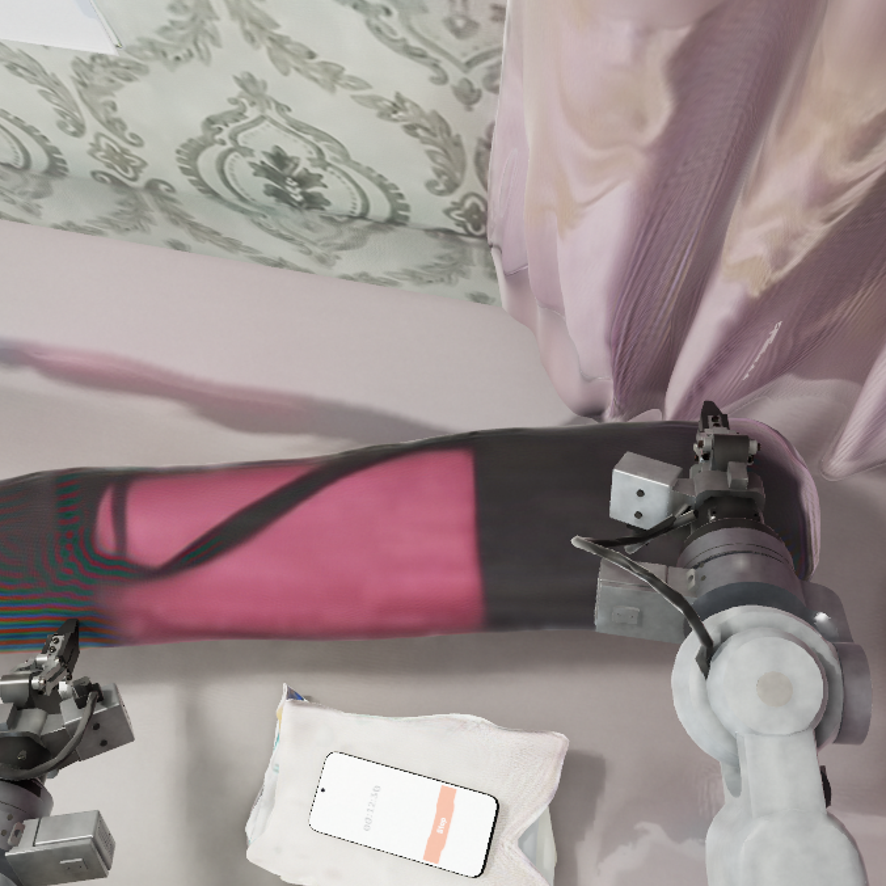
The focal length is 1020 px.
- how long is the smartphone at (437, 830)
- 6.3 inches
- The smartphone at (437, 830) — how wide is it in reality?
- 2.8 inches
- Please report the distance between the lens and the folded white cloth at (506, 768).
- 35.5 inches
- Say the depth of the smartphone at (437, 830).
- 34.6 inches
